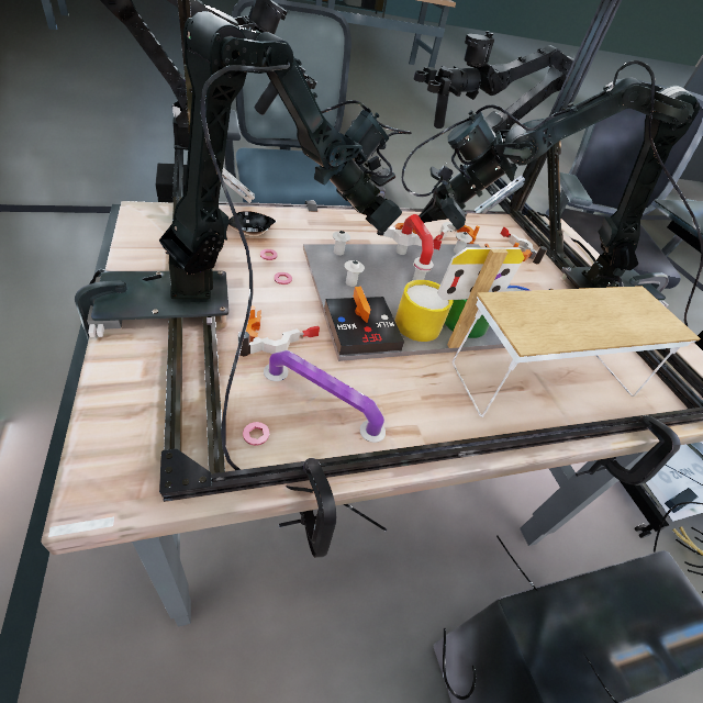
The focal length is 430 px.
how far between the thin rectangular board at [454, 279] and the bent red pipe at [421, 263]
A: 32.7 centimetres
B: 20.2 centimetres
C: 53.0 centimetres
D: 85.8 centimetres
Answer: B
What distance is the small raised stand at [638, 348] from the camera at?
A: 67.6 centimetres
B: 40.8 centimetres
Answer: A
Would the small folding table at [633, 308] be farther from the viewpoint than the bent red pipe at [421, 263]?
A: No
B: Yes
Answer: A
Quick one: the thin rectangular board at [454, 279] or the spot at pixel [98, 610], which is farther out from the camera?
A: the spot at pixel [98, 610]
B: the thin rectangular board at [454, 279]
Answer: A
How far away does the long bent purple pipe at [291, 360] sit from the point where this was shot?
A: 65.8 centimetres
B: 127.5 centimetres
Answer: A
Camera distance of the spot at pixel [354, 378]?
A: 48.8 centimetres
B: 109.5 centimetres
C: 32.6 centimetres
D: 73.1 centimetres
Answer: D
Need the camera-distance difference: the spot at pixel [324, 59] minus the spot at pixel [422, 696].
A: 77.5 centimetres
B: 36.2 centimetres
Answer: A
